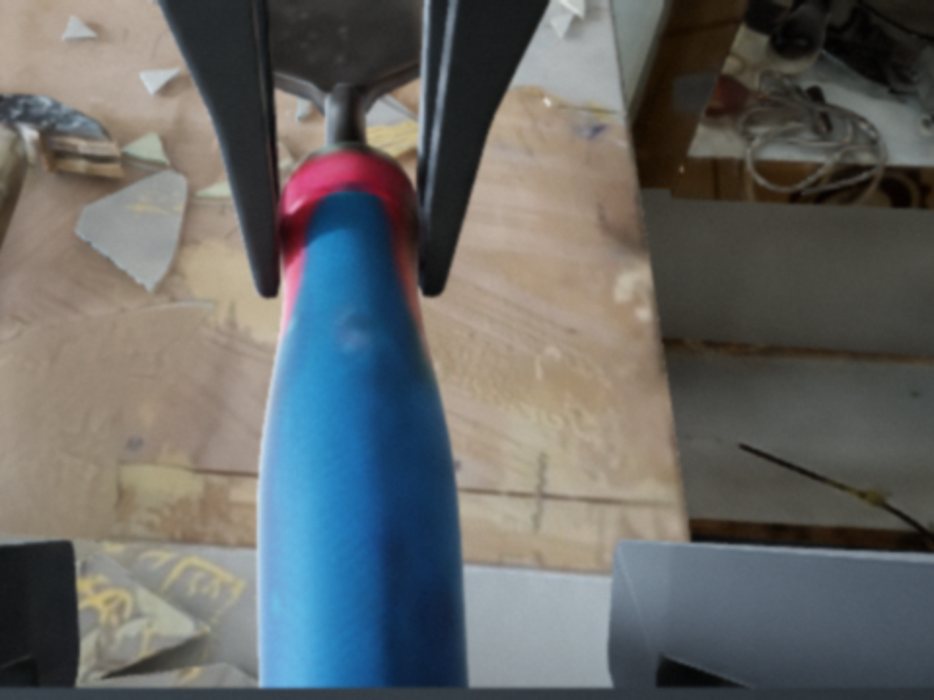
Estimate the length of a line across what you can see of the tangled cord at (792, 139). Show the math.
Real size ≈ 10.5 cm
Edge pixels: (742, 114), (867, 178)
Apparent size = √((867 − 742)² + (178 − 114)²) = 140 px
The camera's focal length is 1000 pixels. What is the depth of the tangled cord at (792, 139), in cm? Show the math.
Distance from the camera = focal length × real size / apparent size = 1000 × 10.5 / 140 = 75.0 cm
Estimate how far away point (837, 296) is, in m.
1.357
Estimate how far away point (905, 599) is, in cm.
5.5
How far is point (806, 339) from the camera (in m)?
1.436
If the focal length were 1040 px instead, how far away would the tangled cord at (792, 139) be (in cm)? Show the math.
Distance from the camera = focal length × real size / apparent size = 1040 × 10.5 / 140 = 78.0 cm
